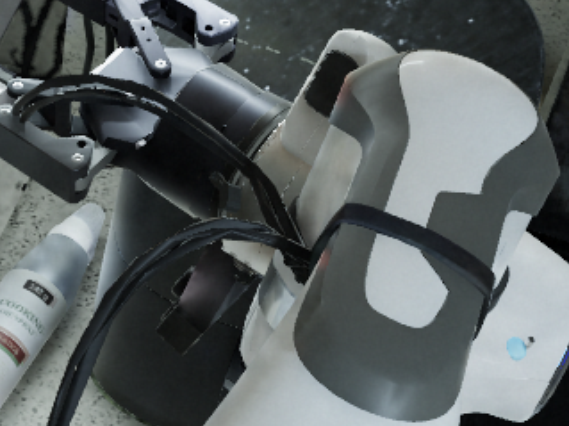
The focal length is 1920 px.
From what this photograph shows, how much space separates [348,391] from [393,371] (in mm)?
17

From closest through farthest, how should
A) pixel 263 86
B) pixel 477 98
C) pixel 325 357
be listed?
pixel 325 357, pixel 477 98, pixel 263 86

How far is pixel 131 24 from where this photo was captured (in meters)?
1.004

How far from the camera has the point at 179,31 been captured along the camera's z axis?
1039mm

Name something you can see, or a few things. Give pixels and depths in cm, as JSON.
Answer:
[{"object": "white spray can", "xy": [24, 319], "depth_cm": 138.6}]

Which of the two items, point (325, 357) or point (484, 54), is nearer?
point (325, 357)

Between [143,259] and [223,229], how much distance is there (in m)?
0.033

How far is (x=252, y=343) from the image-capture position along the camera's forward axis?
850 millimetres

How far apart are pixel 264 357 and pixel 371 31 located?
0.635m

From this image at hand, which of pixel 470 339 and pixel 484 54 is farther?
pixel 484 54

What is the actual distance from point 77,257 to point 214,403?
0.167m

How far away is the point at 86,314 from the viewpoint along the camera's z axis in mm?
1459

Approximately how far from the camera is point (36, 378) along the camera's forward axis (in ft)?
4.652

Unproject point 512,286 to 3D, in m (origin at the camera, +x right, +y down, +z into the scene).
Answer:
(0.106, 0.034, 0.892)

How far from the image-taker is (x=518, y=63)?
1276 millimetres

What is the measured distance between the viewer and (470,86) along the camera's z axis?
0.801 metres

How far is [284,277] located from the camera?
0.835 meters

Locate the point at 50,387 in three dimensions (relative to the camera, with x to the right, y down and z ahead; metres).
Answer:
(-0.172, 0.129, 1.415)
